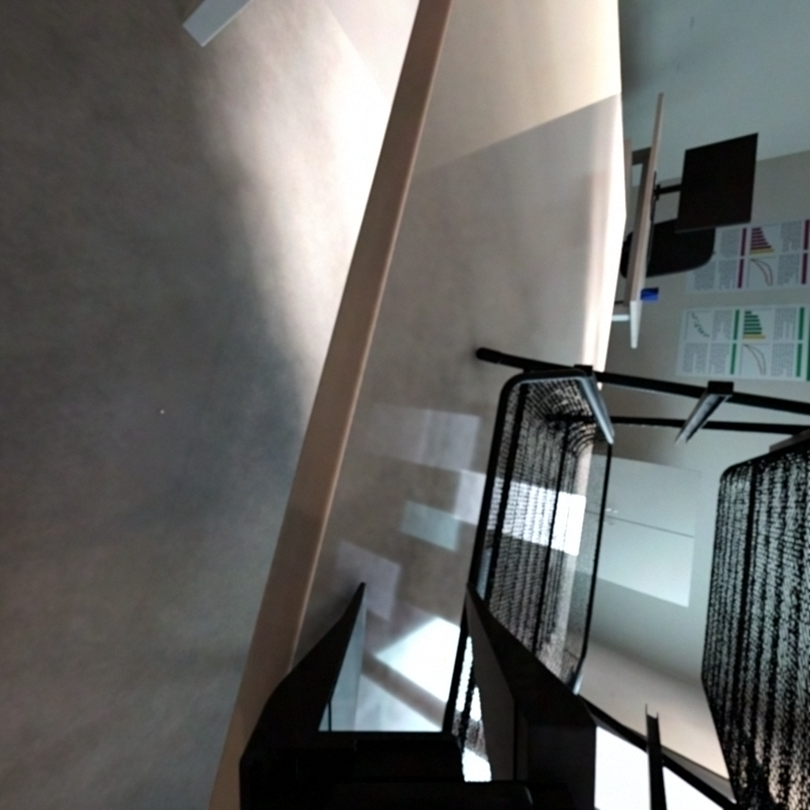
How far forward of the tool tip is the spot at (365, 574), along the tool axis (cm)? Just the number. 0.6
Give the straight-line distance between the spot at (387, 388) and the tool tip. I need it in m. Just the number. 0.106
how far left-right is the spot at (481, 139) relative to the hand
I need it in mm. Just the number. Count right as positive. 47
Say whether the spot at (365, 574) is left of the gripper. yes
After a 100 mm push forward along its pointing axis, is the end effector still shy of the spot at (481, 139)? no
